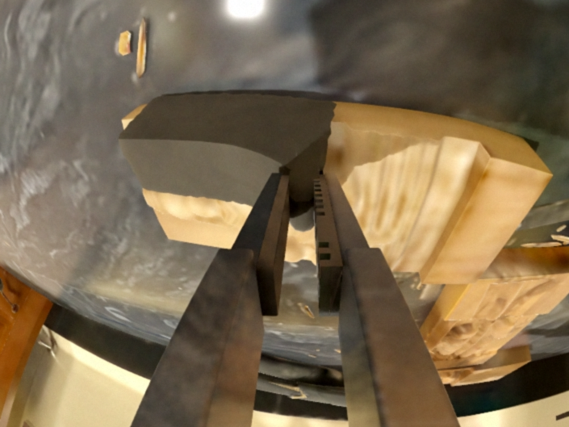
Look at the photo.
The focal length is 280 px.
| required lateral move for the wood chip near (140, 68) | left |
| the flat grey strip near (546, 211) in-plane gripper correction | right 178mm / down 28mm |
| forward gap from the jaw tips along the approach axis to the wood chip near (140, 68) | 54mm |
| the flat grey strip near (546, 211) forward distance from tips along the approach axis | 45mm |
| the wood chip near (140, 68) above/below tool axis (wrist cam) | up 58mm |
